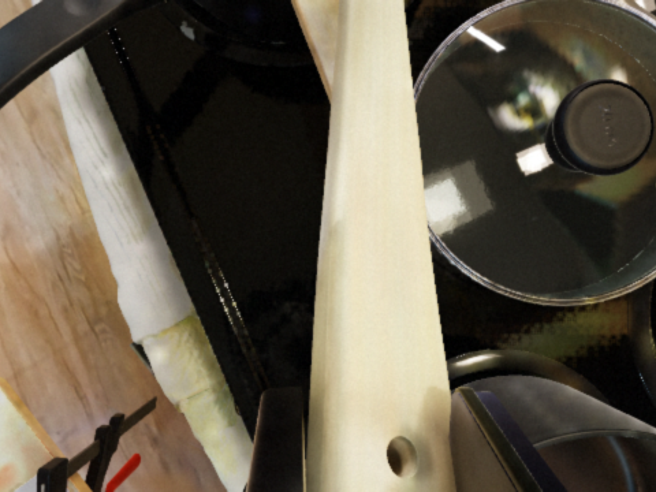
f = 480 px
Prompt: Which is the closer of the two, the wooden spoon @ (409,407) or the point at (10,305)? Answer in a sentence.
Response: Between the wooden spoon @ (409,407) and the point at (10,305), the one more in the foreground is the wooden spoon @ (409,407).

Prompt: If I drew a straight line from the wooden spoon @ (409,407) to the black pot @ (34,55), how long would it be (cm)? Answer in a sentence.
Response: A straight line from the wooden spoon @ (409,407) to the black pot @ (34,55) would be 26.2 cm long.

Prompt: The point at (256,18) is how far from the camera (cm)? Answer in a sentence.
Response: The distance from the camera to the point at (256,18) is 29.6 cm.

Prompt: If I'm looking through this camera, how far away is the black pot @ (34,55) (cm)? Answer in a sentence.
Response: Along the camera's viewing axis, the black pot @ (34,55) is 24.1 cm out.

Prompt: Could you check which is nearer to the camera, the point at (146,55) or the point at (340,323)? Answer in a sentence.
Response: Comparing how far the point at (146,55) and the point at (340,323) are from the camera, the nearer is the point at (340,323).

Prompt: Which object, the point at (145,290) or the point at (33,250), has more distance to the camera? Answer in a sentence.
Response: Of the point at (145,290) and the point at (33,250), the camera is farther from the point at (33,250).

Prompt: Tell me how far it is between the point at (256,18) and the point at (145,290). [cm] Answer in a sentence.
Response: The distance from the point at (256,18) to the point at (145,290) is 23.3 cm.

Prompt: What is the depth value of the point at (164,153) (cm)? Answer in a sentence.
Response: The point at (164,153) has a depth from the camera of 34.3 cm.

